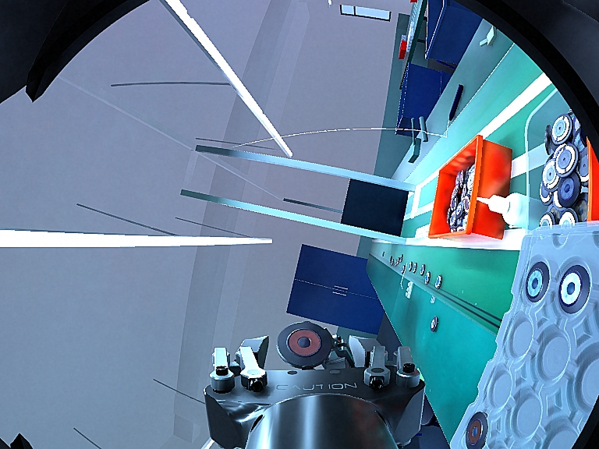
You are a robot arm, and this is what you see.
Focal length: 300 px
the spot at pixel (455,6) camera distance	840 mm
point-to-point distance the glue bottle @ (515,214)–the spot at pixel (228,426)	463 mm
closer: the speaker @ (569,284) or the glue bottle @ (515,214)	the speaker
